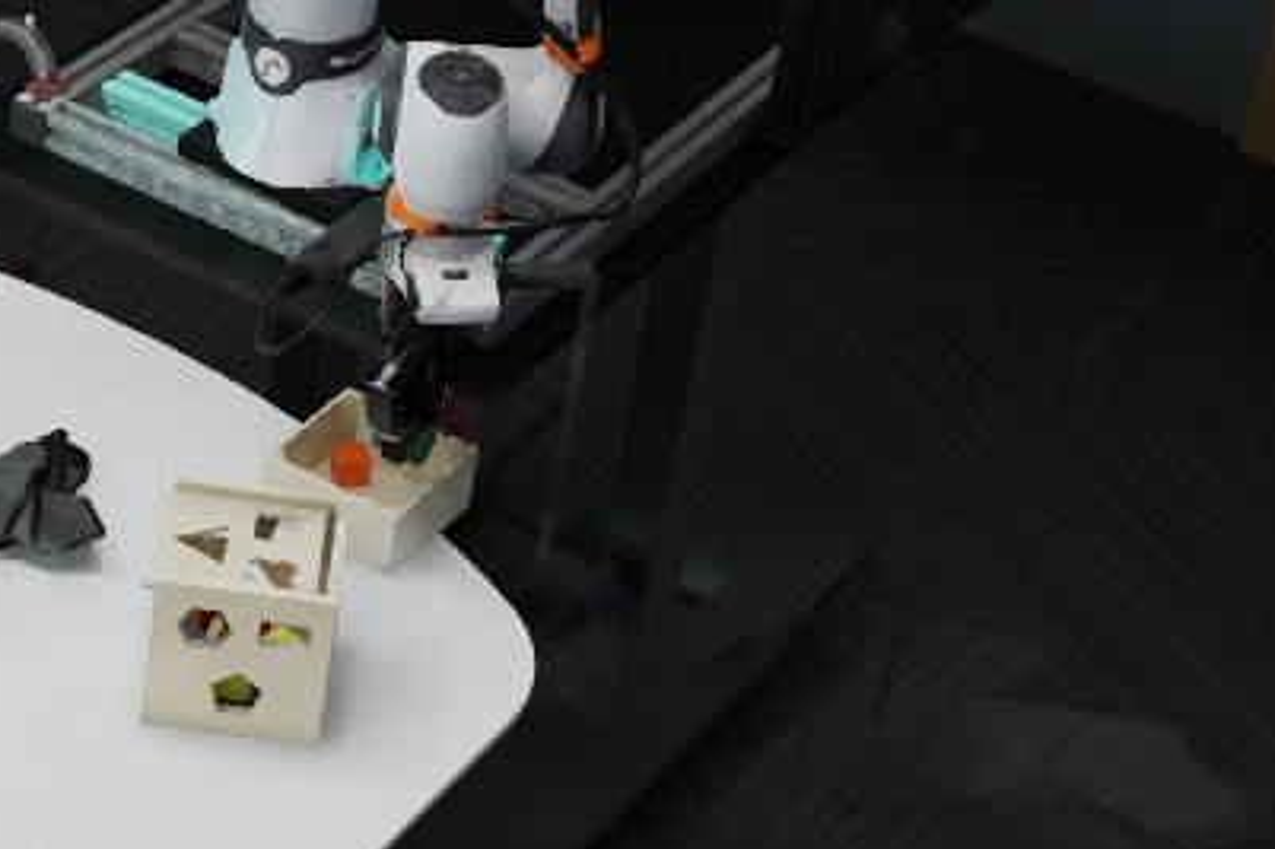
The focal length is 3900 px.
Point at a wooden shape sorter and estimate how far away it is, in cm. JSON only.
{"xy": [176, 672], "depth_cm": 298.4}
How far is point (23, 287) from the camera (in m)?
3.484
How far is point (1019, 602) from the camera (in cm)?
457.9
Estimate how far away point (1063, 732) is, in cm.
439.0
